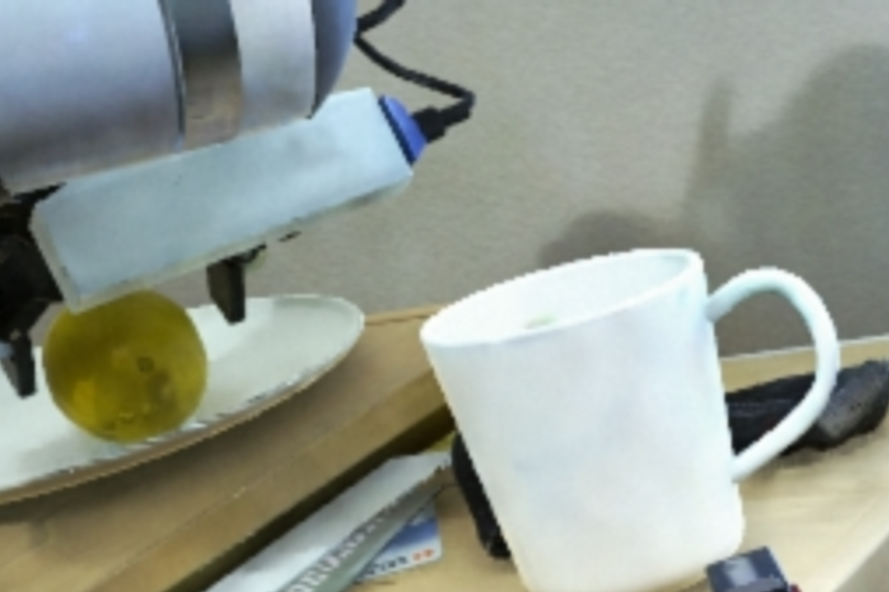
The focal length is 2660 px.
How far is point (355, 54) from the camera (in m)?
1.347
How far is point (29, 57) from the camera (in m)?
0.792
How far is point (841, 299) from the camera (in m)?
1.297
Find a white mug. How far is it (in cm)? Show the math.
Location: (631, 436)
Endpoints: (480, 483), (836, 333)
Apparent span = sqrt((836 - 480)**2 + (483 - 333)**2) = 386 px
Actual span ~ 12.7 cm
Depth = focal length * actual span / apparent span = 2660 * 12.7 / 386 = 87.5 cm
